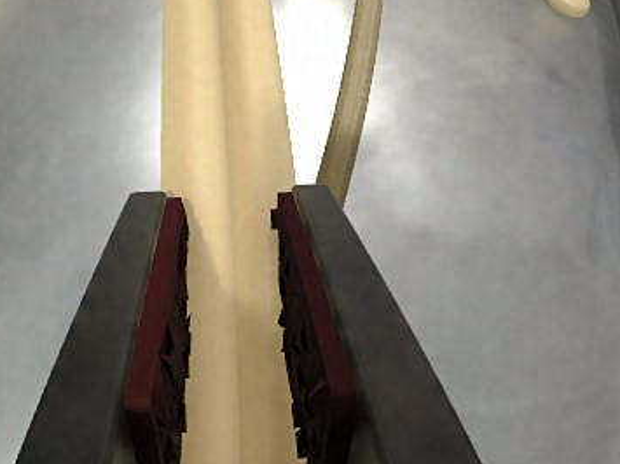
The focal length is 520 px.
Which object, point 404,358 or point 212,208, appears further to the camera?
point 212,208

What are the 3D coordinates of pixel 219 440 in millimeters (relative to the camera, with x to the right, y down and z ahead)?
(-11, 27, 62)

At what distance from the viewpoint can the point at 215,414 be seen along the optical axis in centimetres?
6.3

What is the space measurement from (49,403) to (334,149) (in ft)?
0.454

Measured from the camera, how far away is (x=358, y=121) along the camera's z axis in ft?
0.553

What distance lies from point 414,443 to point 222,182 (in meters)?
0.052

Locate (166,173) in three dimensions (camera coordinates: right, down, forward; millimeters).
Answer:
(-21, -9, 75)

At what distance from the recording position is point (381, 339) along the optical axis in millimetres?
42

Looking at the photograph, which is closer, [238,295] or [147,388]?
[147,388]

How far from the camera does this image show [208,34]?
84 mm

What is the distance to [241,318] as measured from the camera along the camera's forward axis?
0.069m

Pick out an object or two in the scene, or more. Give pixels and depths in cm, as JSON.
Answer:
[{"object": "long pale dough strand", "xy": [336, 166], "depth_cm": 16.0}]

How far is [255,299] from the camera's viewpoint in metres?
0.069

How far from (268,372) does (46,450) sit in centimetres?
3.8

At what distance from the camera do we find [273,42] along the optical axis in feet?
0.286

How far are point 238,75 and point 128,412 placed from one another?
0.200 feet

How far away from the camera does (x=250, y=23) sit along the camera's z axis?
0.281 ft

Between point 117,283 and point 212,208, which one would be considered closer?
point 117,283
